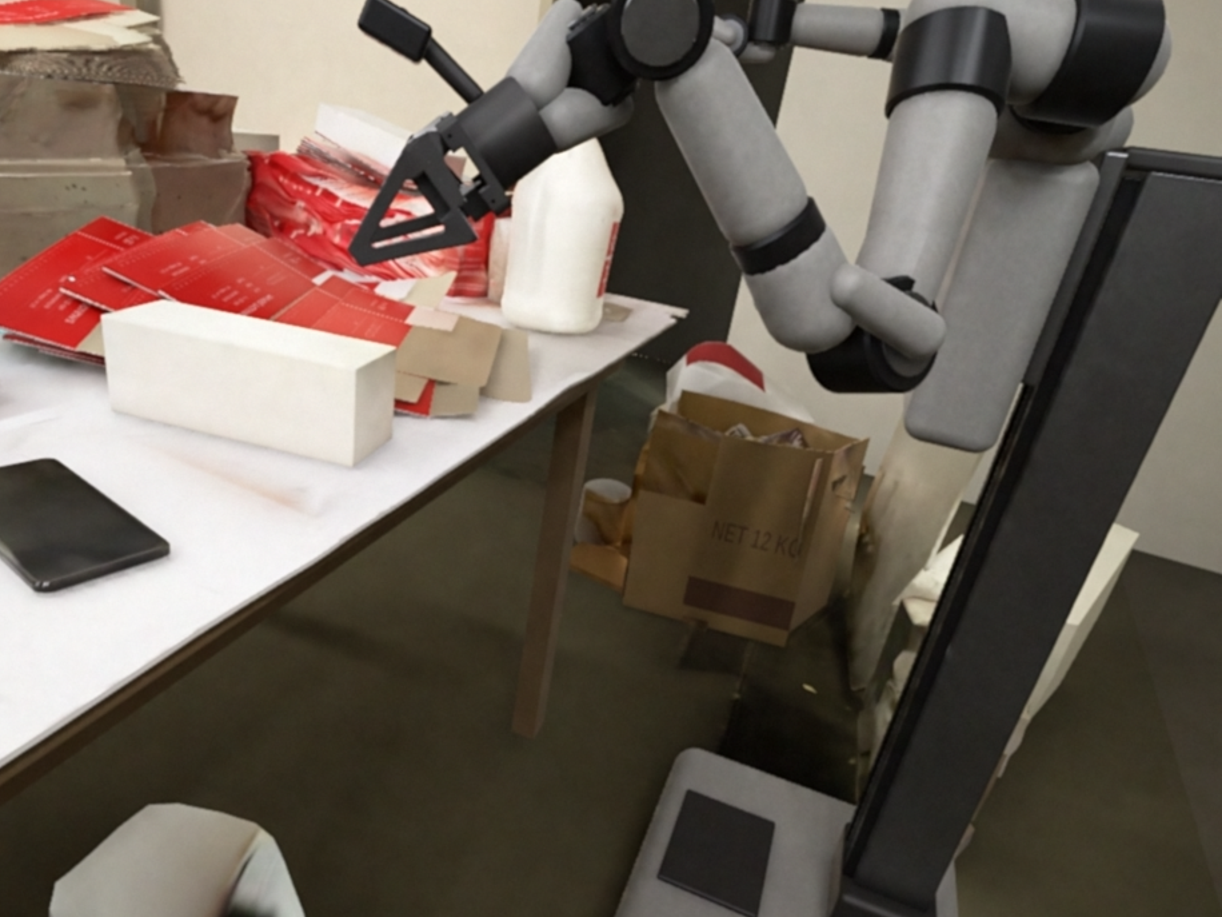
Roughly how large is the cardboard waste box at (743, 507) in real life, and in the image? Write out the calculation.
Physical size: about 61.6 cm
Edge pixels: (713, 628), (769, 409)
Apparent size = sqrt((769 - 713)^2 + (628 - 409)^2) = 226 px
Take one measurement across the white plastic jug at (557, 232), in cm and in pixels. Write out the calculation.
Physical size: about 14.5 cm
Edge pixels: (511, 228), (614, 239)
Apparent size = sqrt((614 - 511)^2 + (239 - 228)^2) = 104 px
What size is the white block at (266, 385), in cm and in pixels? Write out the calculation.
Physical size: about 24.1 cm
Edge pixels: (105, 352), (393, 411)
Apparent size = sqrt((393 - 105)^2 + (411 - 352)^2) = 294 px
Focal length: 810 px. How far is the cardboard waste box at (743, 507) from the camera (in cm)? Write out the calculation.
Depth = focal length * physical size / apparent size = 810 * 61.6 / 226 = 220.8 cm
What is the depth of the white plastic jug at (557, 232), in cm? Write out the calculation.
Depth = focal length * physical size / apparent size = 810 * 14.5 / 104 = 112.9 cm
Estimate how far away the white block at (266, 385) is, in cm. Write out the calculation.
Depth = focal length * physical size / apparent size = 810 * 24.1 / 294 = 66.4 cm
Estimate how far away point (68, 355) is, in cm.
77.6
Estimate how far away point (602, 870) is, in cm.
142.9
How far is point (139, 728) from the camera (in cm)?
159.6
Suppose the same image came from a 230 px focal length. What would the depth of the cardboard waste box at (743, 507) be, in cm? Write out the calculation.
Depth = focal length * physical size / apparent size = 230 * 61.6 / 226 = 62.7 cm
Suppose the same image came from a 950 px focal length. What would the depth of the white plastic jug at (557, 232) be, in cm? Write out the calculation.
Depth = focal length * physical size / apparent size = 950 * 14.5 / 104 = 132.5 cm
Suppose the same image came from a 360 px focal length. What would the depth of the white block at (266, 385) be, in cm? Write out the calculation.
Depth = focal length * physical size / apparent size = 360 * 24.1 / 294 = 29.5 cm
